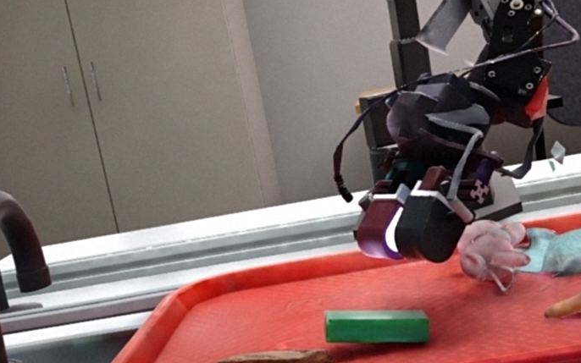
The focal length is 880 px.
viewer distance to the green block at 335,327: 52 centimetres
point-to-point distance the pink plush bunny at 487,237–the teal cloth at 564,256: 5 centimetres
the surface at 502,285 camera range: 61 centimetres
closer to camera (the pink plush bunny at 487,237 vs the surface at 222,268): the pink plush bunny at 487,237
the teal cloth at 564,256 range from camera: 61 centimetres
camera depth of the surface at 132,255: 99 centimetres
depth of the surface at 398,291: 65 centimetres
